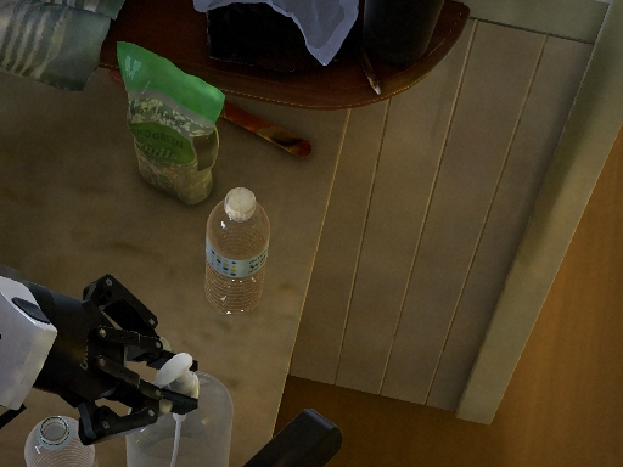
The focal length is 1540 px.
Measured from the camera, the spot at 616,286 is 2.67 metres away.
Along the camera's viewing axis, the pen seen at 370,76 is 1.57 metres out.
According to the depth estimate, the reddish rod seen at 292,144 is 1.70 metres from the camera.
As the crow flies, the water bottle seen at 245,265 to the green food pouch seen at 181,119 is 0.16 metres.
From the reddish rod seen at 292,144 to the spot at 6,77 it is 0.33 metres.
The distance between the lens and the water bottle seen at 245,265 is 1.50 metres.
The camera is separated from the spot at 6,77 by 1.73 metres.
